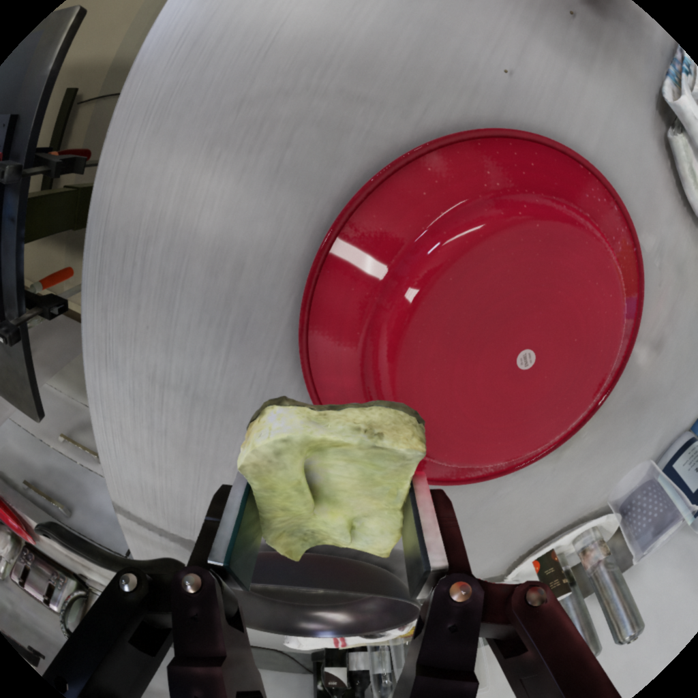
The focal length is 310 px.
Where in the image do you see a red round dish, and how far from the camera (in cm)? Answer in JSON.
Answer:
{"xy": [518, 313], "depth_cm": 14.3}

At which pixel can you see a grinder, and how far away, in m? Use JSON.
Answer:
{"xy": [594, 557], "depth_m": 0.293}

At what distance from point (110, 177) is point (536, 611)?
9.91 inches

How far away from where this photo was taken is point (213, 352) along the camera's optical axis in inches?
6.86

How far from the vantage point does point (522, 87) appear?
4.14 inches

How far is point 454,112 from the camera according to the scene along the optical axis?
0.116 metres

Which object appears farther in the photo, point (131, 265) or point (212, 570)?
point (131, 265)

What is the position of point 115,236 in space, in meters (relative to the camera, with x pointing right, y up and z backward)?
(-0.137, 0.066, -0.137)

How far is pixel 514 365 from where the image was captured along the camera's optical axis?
15.8 cm

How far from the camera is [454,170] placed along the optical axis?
0.124m

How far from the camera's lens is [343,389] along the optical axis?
0.179 m

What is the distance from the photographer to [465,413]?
6.74 inches

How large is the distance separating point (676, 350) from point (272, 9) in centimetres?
41.9

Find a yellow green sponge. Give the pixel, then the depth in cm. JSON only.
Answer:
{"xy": [365, 472], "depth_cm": 8.1}

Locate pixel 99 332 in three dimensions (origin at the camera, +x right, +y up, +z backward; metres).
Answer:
(-0.172, 0.011, -0.165)

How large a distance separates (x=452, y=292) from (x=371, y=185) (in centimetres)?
6.2

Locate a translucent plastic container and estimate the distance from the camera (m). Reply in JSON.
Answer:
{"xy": [637, 506], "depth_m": 0.231}

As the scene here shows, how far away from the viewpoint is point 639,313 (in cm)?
16.3

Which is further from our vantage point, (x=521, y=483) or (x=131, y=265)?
(x=521, y=483)

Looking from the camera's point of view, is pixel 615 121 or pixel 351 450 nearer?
pixel 351 450

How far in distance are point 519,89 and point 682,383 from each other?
0.362 meters
